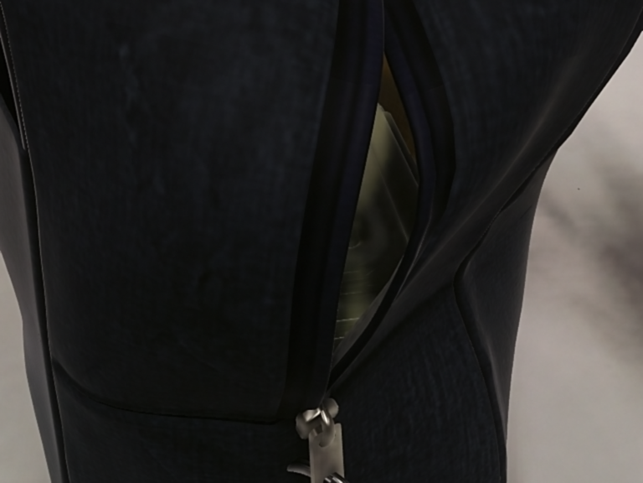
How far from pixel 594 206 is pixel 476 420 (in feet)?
0.60

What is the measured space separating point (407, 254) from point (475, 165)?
0.01m

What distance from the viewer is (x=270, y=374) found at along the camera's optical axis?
0.09 m

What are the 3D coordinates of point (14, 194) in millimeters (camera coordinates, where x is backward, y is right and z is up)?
(-100, -52, 8)

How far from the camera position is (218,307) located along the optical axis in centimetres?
7.7

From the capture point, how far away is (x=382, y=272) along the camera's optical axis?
14.8 cm

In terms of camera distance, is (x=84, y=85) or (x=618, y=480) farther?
(x=618, y=480)

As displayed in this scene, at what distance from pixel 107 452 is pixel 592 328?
0.19 m

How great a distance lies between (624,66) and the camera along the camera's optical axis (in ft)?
1.41

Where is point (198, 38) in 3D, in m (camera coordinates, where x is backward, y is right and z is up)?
(-0.067, -0.014, 0.023)

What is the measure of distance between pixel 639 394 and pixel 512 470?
5.8cm

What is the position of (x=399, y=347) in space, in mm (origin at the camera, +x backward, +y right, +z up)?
(-127, 17, -23)

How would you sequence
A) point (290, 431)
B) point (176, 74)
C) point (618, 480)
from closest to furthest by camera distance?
point (176, 74), point (290, 431), point (618, 480)

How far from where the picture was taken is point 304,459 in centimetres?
11.0

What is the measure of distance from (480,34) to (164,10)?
0.04 m

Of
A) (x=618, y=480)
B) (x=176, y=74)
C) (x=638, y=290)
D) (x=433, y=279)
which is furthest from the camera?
(x=638, y=290)

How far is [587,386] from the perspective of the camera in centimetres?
20.8

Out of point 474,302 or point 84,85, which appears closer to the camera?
point 84,85

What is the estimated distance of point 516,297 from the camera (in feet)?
0.59

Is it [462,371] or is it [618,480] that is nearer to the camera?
[462,371]

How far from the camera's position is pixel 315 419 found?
97 mm

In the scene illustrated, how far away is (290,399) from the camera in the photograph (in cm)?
9.5
